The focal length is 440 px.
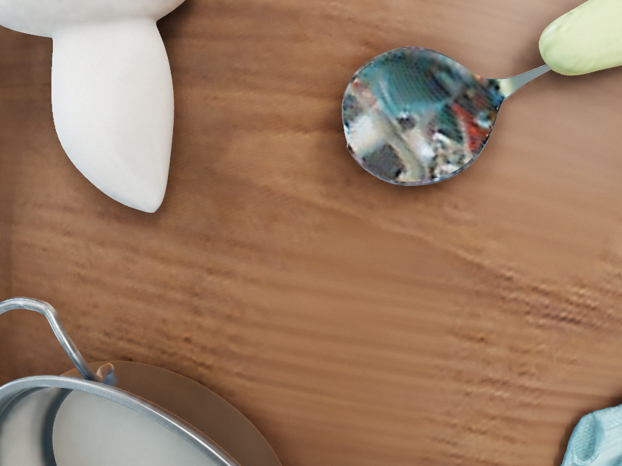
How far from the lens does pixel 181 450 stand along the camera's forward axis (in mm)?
112

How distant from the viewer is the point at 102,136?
8.3 centimetres

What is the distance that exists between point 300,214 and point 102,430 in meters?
0.089

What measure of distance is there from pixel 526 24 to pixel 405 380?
3.92 inches

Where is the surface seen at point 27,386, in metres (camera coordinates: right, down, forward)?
(-0.064, 0.033, 0.080)

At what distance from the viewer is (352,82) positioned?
0.296 feet

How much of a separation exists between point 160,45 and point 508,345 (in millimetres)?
115

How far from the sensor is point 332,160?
106 millimetres

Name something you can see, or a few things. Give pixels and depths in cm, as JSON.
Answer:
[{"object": "spoon", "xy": [406, 96], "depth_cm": 9.7}]

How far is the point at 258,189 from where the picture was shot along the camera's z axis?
0.108 m

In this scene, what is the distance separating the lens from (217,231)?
11.0cm

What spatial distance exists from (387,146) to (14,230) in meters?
0.113

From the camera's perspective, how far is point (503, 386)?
107 millimetres

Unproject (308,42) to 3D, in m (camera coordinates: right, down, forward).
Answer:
(0.000, -0.048, 0.103)

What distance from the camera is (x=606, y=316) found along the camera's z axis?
102mm
